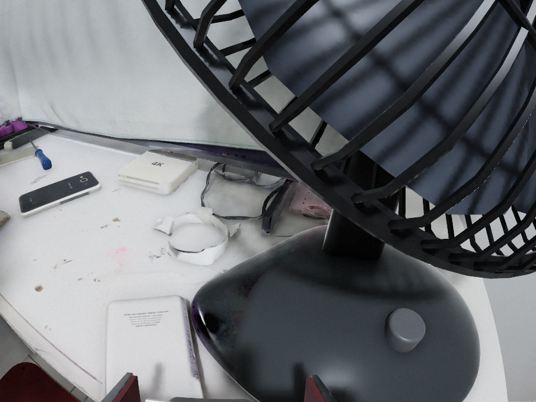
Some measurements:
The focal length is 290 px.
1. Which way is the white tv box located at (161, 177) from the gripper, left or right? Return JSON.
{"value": "left"}
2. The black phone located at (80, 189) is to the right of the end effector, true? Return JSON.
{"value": false}
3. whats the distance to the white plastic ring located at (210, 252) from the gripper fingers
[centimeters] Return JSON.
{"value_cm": 18.8}
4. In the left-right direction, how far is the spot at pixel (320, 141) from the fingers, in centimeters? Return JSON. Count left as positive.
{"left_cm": -11.8}
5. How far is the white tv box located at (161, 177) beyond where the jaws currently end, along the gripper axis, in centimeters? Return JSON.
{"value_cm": 28.4}
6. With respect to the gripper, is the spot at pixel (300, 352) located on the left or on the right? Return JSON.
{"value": "right"}
